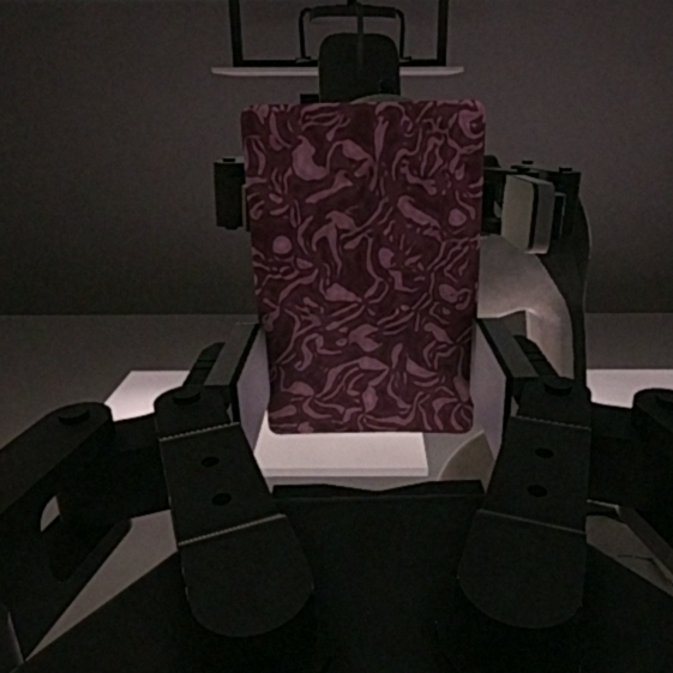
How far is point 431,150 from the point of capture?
5.42 inches

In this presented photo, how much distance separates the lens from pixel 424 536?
0.256 feet

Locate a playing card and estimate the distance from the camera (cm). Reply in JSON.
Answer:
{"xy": [385, 282], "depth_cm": 15.0}

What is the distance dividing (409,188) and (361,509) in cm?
8.3

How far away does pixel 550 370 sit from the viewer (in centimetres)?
13.0

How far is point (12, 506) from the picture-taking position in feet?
0.287

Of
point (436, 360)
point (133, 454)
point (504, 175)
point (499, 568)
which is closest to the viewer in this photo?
point (499, 568)

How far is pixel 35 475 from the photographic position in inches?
3.67

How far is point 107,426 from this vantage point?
0.108 metres

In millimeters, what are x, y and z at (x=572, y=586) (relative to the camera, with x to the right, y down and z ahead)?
(23, 24, 58)

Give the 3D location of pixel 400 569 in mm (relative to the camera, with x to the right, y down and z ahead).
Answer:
(8, 28, 73)

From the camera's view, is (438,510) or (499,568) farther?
(438,510)

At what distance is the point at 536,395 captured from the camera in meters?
0.109

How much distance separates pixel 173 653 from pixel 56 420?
0.057 metres

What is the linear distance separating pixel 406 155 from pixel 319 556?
9.5 cm

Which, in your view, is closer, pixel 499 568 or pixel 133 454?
pixel 499 568

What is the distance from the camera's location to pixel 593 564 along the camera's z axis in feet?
0.237

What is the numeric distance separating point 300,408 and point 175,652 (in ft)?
0.332
